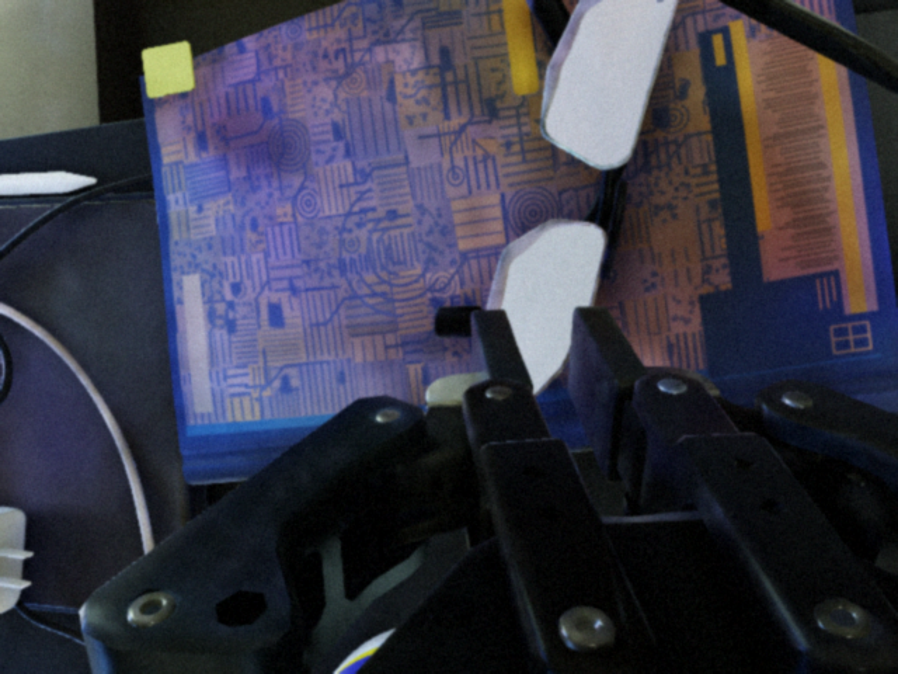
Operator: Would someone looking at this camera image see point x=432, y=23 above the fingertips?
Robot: Yes.
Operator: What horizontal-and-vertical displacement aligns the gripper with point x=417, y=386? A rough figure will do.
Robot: 3 cm to the left and 5 cm down should do it.
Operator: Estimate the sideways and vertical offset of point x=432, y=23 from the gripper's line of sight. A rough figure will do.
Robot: Slide 2 cm to the left and 6 cm up.
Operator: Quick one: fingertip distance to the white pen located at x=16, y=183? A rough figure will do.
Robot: Approximately 29 cm.
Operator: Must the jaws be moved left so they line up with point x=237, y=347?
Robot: yes
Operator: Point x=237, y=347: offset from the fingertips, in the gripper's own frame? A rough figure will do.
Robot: The fingertips will meet point x=237, y=347 after a gripper-frame move of 9 cm to the left, 4 cm down and 10 cm forward.
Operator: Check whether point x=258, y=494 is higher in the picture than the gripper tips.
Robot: No.
